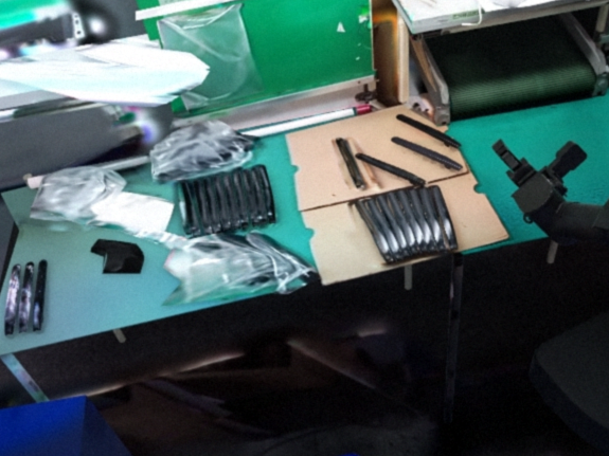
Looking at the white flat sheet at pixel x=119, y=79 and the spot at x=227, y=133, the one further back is the spot at x=227, y=133.
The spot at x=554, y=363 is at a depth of two hundred nine centimetres.
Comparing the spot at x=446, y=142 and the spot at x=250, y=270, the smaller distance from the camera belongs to the spot at x=250, y=270.
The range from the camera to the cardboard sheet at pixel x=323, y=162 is one hundred eighty-nine centimetres.
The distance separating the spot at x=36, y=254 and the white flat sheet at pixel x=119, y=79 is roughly fifty-three centimetres.
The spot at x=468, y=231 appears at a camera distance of one hundred sixty-four centimetres.
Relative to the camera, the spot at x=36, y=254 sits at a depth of one hundred seventy-seven centimetres.
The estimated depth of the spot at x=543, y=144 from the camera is one hundred eighty-three centimetres.
